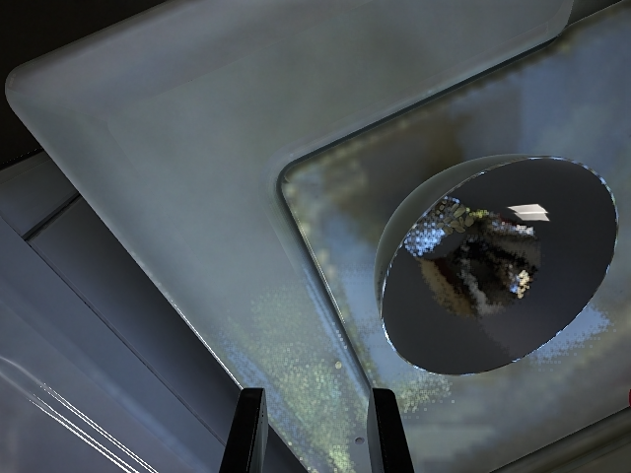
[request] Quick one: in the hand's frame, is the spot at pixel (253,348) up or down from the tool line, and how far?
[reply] The gripper's vertical error to the spot at pixel (253,348), expressed in its own frame, is 75 mm down.
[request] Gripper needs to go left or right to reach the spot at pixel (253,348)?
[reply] Left!
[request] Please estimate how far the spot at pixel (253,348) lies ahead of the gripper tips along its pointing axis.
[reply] 100 mm from the fingertips.
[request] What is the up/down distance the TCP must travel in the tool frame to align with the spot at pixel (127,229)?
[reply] 23 mm up relative to the gripper axis.
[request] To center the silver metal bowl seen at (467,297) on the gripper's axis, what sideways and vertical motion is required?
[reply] In the tool frame, pointing the fingers straight at the silver metal bowl seen at (467,297) calls for a shift of 98 mm right and 36 mm down.
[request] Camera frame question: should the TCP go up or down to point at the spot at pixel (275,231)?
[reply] Move up in the image.
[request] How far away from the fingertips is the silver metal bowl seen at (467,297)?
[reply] Around 149 mm to the silver metal bowl seen at (467,297).
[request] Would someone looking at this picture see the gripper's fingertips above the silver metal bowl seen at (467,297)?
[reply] No.
